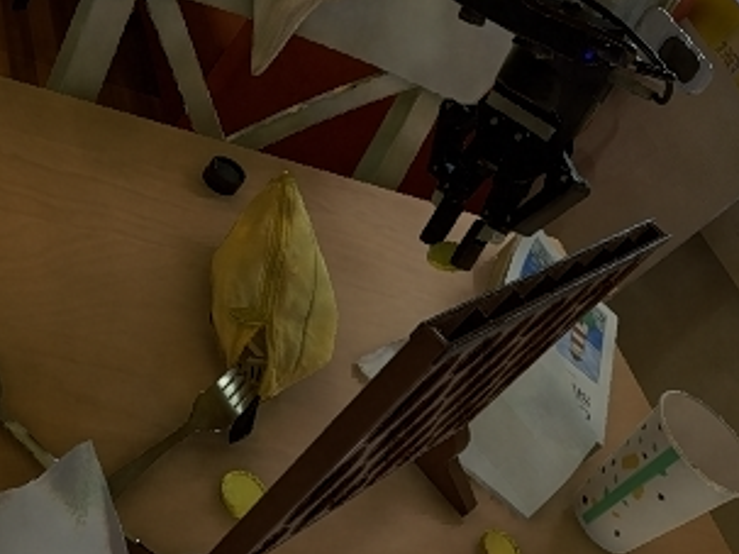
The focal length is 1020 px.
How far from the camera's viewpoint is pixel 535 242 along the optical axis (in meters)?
0.949

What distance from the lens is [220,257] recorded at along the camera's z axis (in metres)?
0.724

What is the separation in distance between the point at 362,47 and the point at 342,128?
2.624 feet

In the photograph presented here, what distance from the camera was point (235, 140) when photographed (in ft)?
3.136

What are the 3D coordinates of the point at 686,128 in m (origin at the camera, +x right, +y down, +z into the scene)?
(0.539, -0.253, 1.792)

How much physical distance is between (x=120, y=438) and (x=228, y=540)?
0.456 feet

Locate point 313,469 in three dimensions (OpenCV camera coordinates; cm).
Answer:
(-2.4, 8.3, 43.5)

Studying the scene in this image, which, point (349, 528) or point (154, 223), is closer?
point (349, 528)

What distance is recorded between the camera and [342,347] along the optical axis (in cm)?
76.4

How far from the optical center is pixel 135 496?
562 millimetres

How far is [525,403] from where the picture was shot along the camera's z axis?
806 millimetres

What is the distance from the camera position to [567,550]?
2.476 ft

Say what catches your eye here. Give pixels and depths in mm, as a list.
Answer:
- white cup (615, 501): 759 mm
- brown game rack (401, 396): 403 mm

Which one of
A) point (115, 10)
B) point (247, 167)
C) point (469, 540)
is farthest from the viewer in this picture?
point (247, 167)

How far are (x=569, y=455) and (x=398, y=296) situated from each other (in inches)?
7.37

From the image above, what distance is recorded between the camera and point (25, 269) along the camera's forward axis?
63.1 cm

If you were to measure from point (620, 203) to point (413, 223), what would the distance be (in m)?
0.981

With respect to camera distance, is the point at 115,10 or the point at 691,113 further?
the point at 691,113
